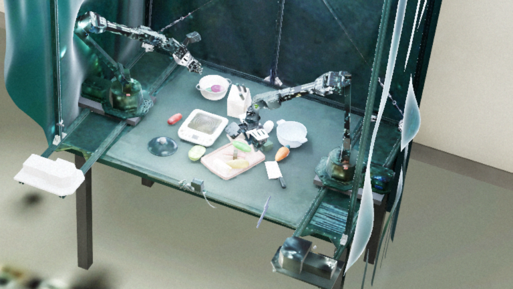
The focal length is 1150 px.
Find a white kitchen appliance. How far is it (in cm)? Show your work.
Position in the image: (198, 122)
Endpoints: (183, 121), (220, 134)
Size in the image = sqrt((220 - 183)**2 + (134 - 121)**2) = 39 px
Actual size ~ 16.0 cm
Distance from the camera = focal length * actual size / size in the image = 1150 * 16.0 / 39 = 471.8 cm
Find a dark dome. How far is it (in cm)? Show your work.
Position in the image: (157, 144)
Endpoints: (147, 146), (177, 146)
Size in the image = 177 - 147 = 30 px
Actual size ~ 11.6 cm
Distance from the camera = focal length * actual size / size in the image = 1150 * 11.6 / 30 = 444.7 cm
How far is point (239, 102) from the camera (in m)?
4.64
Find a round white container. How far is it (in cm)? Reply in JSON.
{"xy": [205, 80], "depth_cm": 483.9}
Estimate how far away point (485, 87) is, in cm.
540.6
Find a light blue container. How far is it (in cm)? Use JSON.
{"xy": [284, 130], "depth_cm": 465.3}
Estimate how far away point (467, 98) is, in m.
5.48
